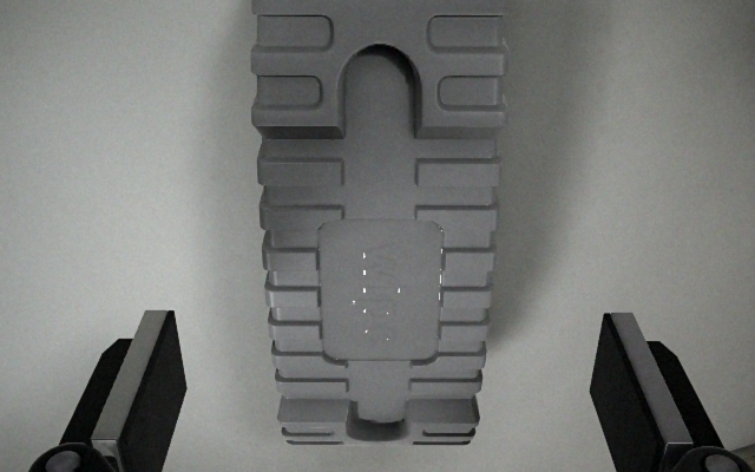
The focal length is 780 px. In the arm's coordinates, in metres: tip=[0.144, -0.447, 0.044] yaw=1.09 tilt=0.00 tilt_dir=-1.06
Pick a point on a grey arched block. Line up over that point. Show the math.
Grey arched block: pixel (389, 77)
Where the gripper would land: (385, 301)
Error right in the image ≈ 0.001 m
Error up in the image ≈ 0.050 m
Image right, in the arm's axes = (cos(yaw), sin(yaw)) = (cos(1.09), sin(1.09)) = (0.462, 0.887)
Image up, in the arm's axes = (-sin(yaw), cos(yaw)) = (-0.887, 0.462)
Move = error right × image right + error up × image up = 0.001 × (0.462, 0.887) + 0.050 × (-0.887, 0.462) = (-0.044, 0.024) m
Target = tip + move = (0.144, -0.447) + (-0.044, 0.024) = (0.100, -0.423) m
Distance to move = √((-0.044)² + 0.024²) = 0.050 m
Lined up before moving (within 0.02 m)? 0.050 ≥ 0.02, so no
